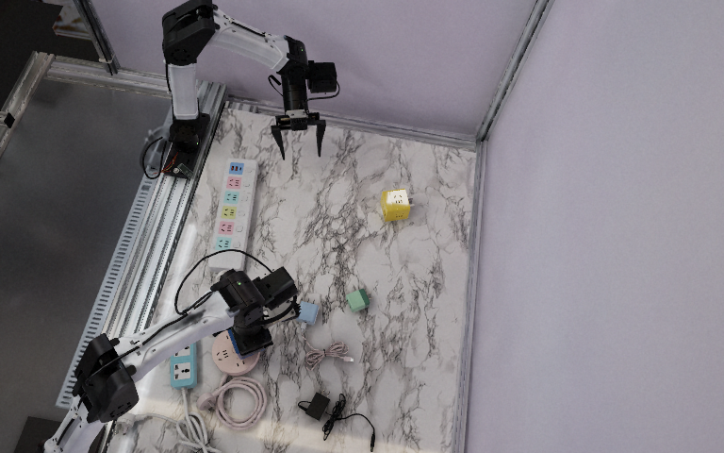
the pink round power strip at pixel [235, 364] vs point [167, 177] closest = the pink round power strip at pixel [235, 364]
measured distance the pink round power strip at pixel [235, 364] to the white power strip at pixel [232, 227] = 0.33 meters
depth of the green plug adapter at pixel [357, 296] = 1.31 meters
